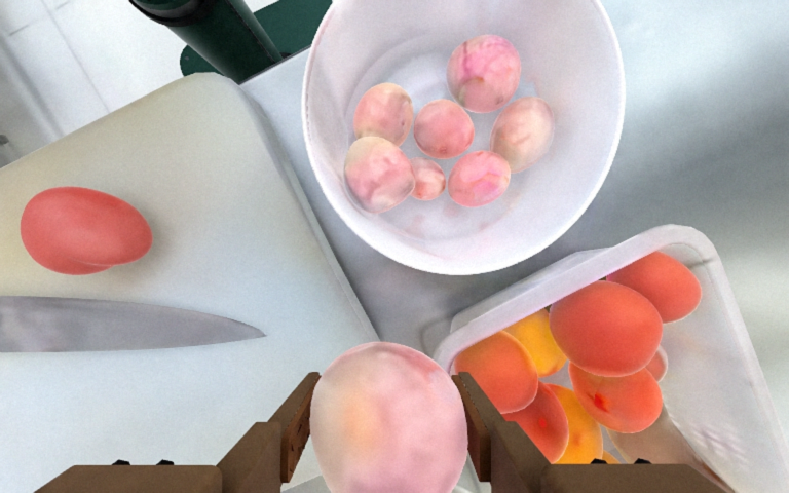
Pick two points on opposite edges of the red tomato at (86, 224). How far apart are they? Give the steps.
True size ≈ 5.7 cm
Edges: (86, 188), (86, 275)
Size in the image = 275 - 188 = 87 px
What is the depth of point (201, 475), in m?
0.043
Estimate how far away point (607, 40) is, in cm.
14.6
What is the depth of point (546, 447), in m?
0.163
